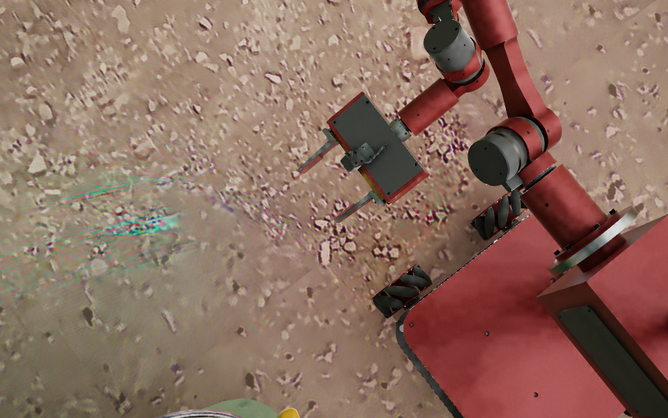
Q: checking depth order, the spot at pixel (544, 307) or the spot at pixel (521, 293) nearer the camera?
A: the spot at pixel (544, 307)
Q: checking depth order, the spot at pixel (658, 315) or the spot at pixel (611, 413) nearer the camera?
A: the spot at pixel (658, 315)
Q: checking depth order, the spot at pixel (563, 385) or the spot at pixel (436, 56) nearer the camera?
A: the spot at pixel (436, 56)
